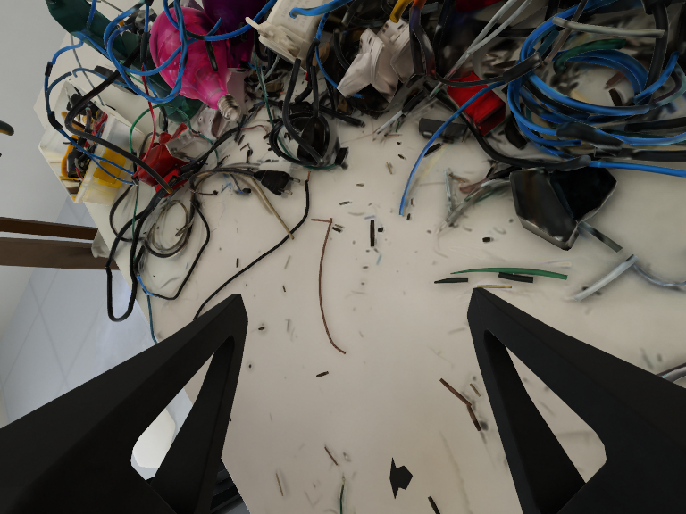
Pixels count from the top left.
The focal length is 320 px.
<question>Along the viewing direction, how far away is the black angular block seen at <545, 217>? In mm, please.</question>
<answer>roughly 197 mm</answer>
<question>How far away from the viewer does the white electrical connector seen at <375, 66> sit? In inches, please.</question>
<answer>roughly 9.7 in</answer>
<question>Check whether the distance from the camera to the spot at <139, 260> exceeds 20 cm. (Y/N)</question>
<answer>Y</answer>
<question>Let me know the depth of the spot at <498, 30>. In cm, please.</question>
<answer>roughly 21.5 cm</answer>
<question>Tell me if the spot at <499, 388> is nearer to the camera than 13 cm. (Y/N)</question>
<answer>Y</answer>
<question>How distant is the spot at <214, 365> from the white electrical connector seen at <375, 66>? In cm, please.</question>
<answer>roughly 24.1 cm</answer>
